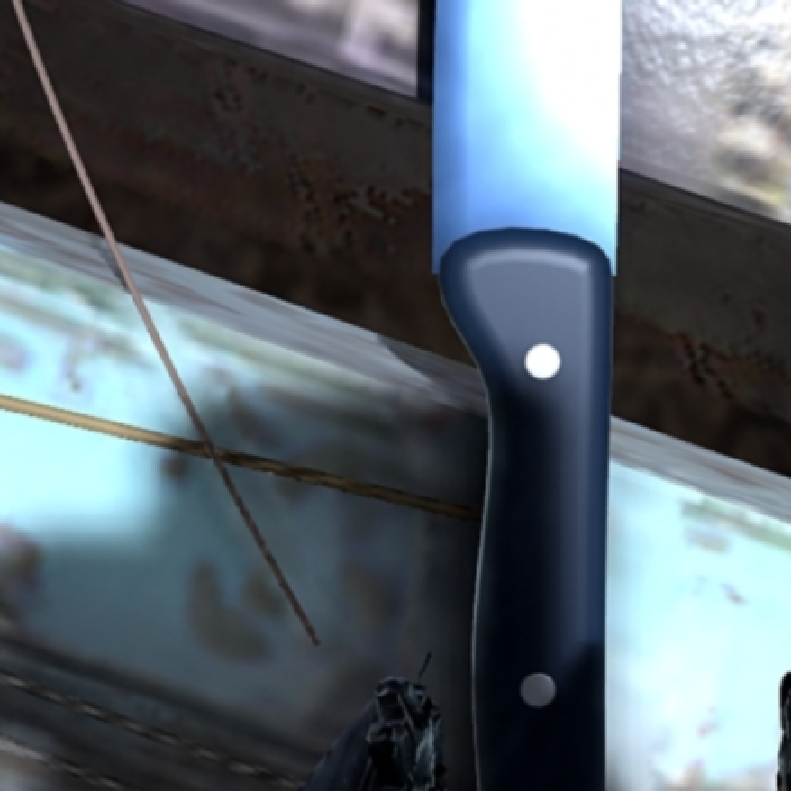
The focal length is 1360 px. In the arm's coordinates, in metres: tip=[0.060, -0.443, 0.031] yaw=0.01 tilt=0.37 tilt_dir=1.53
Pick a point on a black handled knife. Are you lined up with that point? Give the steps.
Black handled knife: pixel (507, 294)
Spot straight below the gripper: (562, 574)
Gap right in the picture ~ -0.007 m
Gap up in the picture ~ 0.033 m
Picture right, in the arm's axes = (cos(yaw), sin(yaw)) = (cos(0.01), sin(0.01)) = (1.000, 0.010)
Picture up, in the arm's axes = (-sin(yaw), cos(yaw)) = (-0.010, 1.000)
Move = gap right * picture right + gap up * picture up = -0.007 * (1.000, 0.010) + 0.033 * (-0.010, 1.000) = (-0.007, 0.033) m
New position = tip + move = (0.060, -0.443) + (-0.007, 0.033) = (0.053, -0.410) m
Length of the move = sqrt((-0.007)**2 + 0.033**2) = 0.034 m
Lined up (within 0.02 m)? 0.034 >= 0.02, so no
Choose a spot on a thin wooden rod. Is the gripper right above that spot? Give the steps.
Thin wooden rod: pixel (123, 431)
Spot straight below the gripper: (562, 574)
Gap right in the picture ~ -0.055 m
Gap up in the picture ~ 0.016 m
Picture right, in the arm's axes = (cos(yaw), sin(yaw)) = (cos(0.01), sin(0.01)) = (1.000, 0.010)
Picture up, in the arm's axes = (-sin(yaw), cos(yaw)) = (-0.010, 1.000)
Move = gap right * picture right + gap up * picture up = -0.055 * (1.000, 0.010) + 0.016 * (-0.010, 1.000) = (-0.055, 0.015) m
New position = tip + move = (0.060, -0.443) + (-0.055, 0.015) = (0.005, -0.428) m
Length of the move = sqrt((-0.055)**2 + 0.015**2) = 0.057 m
Lined up (within 0.02 m)? 0.057 >= 0.02, so no
